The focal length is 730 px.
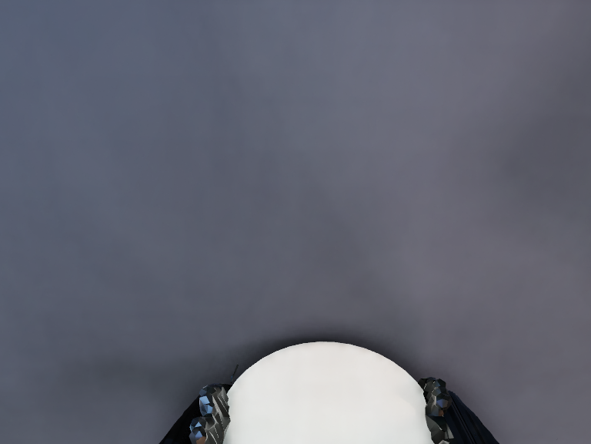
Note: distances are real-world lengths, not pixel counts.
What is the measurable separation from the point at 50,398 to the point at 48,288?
0.020 metres

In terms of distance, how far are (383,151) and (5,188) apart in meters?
0.044

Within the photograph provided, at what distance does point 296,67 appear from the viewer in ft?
0.254

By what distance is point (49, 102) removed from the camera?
0.264ft

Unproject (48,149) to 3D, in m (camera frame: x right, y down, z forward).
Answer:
(-0.028, -0.008, 0.083)

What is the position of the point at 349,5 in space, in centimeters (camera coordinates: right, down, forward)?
(0.5, -2.2, 7.4)

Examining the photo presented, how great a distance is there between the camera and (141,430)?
0.353 ft

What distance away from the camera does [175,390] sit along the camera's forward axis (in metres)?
0.103

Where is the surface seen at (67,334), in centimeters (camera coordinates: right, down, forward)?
(-3.0, 1.5, 9.8)

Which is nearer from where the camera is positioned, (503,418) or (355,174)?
(355,174)

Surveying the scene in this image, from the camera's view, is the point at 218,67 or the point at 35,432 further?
the point at 35,432

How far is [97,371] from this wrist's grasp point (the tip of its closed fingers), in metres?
0.032

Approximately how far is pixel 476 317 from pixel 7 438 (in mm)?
70

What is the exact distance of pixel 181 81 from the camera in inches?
3.10

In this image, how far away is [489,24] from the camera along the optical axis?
2.93 inches

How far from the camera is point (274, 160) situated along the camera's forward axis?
83 mm

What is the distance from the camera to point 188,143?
0.271 ft

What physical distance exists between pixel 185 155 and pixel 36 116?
1.6 centimetres

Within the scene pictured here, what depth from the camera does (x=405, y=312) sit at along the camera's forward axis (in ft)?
0.311

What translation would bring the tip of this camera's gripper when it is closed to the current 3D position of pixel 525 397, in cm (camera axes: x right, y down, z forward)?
(2.8, -0.1, 0.5)

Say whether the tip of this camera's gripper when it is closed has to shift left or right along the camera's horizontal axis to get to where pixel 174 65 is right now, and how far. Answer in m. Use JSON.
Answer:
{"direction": "left", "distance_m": 0.017}

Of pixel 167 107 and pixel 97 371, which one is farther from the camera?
pixel 97 371

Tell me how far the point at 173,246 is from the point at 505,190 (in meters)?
0.040
